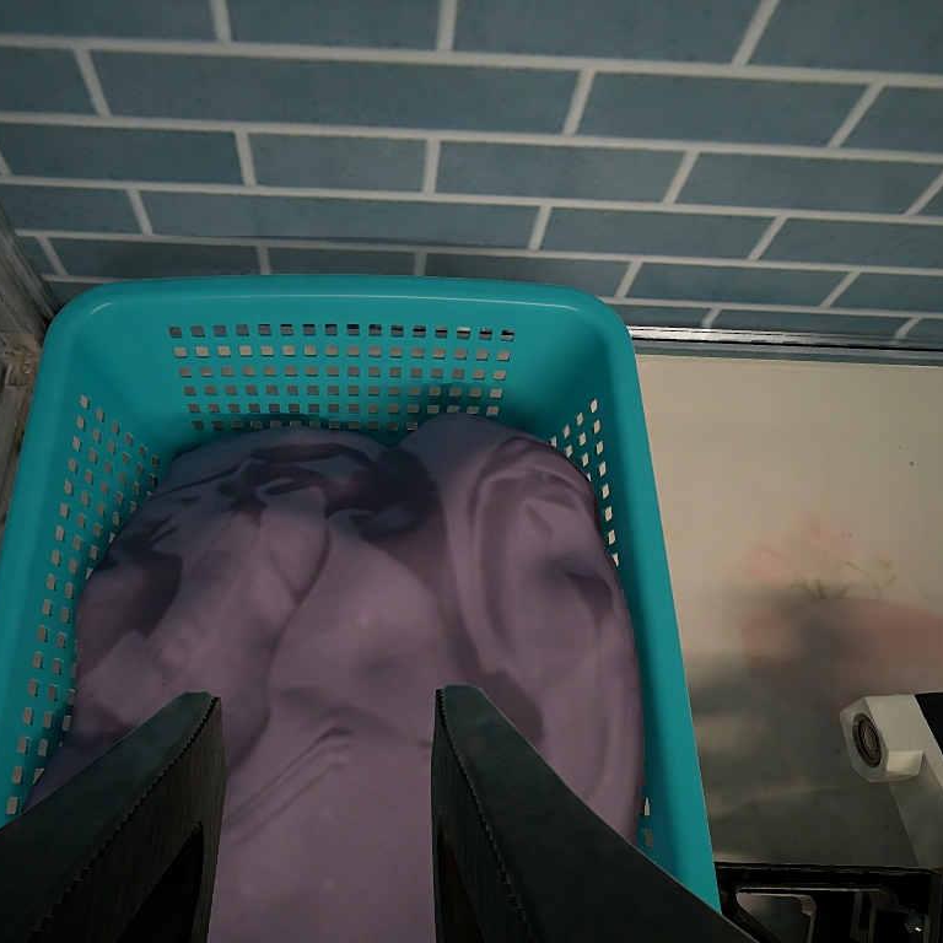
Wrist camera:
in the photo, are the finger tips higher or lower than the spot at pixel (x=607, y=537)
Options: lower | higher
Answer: lower
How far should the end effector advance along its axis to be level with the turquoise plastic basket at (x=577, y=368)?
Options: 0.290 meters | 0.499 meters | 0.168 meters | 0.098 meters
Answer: 0.290 meters
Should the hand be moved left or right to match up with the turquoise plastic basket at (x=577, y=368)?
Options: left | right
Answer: right
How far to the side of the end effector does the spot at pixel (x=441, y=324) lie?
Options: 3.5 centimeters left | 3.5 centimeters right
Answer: 3.5 centimeters right
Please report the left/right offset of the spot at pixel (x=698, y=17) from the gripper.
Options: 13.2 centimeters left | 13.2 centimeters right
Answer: 13.2 centimeters right
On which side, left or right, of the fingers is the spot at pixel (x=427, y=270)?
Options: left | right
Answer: right
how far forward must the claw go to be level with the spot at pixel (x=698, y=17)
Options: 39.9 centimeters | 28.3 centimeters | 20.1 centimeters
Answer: 28.3 centimeters
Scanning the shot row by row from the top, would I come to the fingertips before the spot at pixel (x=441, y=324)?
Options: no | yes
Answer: no
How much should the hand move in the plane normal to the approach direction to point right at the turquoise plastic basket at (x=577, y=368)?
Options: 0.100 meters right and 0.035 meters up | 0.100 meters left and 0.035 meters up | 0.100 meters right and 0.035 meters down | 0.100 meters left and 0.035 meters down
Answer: 0.100 meters right and 0.035 meters down
